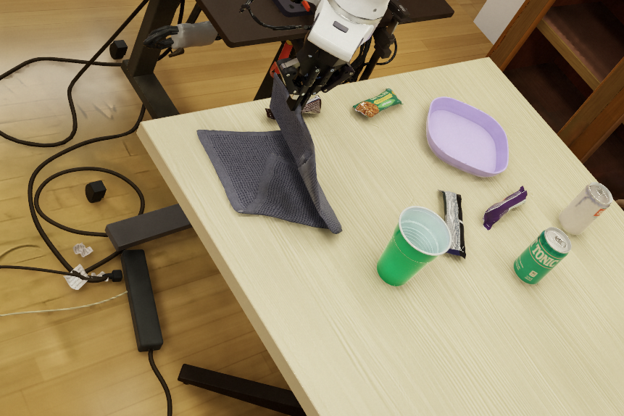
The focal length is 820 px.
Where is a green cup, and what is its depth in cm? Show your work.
Position in the image: (419, 235)
Edges: (398, 286), (434, 212)
Apparent span = √((434 - 398)² + (286 - 212)²) = 82 px
Physical span ≈ 13.3 cm
Depth = focal length × physical span / apparent span = 820 × 13.3 / 82 = 133.0 cm
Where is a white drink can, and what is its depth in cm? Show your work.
Position in the image: (583, 216)
Edges: (564, 229), (606, 187)
Apparent span = √((606 - 564)² + (229 - 187)²) = 59 px
Physical span ≈ 11.5 cm
Depth = focal length × physical span / apparent span = 820 × 11.5 / 59 = 159.8 cm
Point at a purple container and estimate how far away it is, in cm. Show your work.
Position in the image: (448, 140)
Edges: (426, 120), (508, 156)
Apparent span = √((508 - 426)² + (156 - 120)²) = 90 px
Physical span ≈ 18.7 cm
Depth = focal length × physical span / apparent span = 820 × 18.7 / 90 = 170.4 cm
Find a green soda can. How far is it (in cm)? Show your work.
Position in the image: (532, 272)
Edges: (519, 278), (564, 233)
Apparent span = √((564 - 519)² + (278 - 233)²) = 64 px
Physical span ≈ 11.4 cm
Depth = focal length × physical span / apparent span = 820 × 11.4 / 64 = 146.1 cm
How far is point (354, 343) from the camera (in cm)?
120.8
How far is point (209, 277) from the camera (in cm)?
202.9
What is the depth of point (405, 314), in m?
1.288
